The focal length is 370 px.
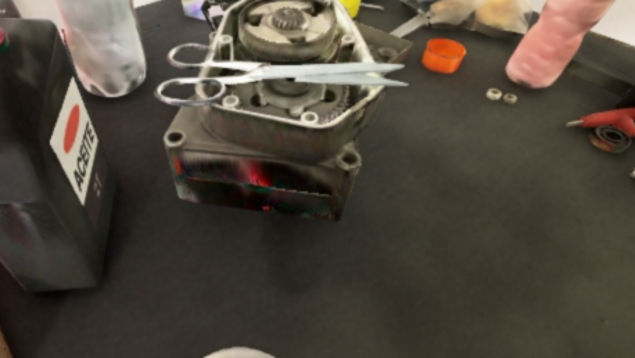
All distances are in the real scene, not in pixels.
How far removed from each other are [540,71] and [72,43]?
1.880ft

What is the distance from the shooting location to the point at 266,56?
0.998 feet

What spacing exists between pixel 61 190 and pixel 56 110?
0.177 feet

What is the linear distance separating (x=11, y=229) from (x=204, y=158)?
13.6cm

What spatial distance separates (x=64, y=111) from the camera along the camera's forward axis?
222mm

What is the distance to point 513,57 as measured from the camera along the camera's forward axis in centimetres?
56.2

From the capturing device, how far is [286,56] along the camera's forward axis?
0.30m

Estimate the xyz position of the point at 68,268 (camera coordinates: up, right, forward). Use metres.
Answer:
(-0.068, -0.190, 0.251)

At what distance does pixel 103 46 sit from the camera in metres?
0.38

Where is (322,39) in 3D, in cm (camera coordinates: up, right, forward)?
(11.3, -0.1, 30.7)

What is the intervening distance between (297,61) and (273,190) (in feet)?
0.37

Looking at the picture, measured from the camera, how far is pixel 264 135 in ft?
0.83

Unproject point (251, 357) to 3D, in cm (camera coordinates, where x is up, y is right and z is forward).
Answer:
(-5.6, -2.3, 11.8)

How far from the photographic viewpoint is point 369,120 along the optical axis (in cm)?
28.5

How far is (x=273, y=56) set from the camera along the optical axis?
0.993 ft

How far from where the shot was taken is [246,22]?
0.33 meters
